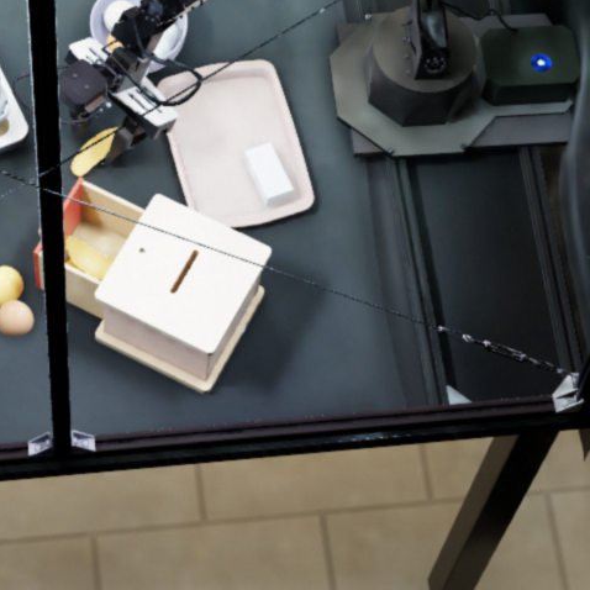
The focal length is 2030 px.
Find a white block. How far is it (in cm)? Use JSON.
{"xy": [273, 178], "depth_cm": 241.2}
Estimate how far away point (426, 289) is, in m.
2.362
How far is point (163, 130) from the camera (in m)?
2.364
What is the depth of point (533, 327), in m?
2.368
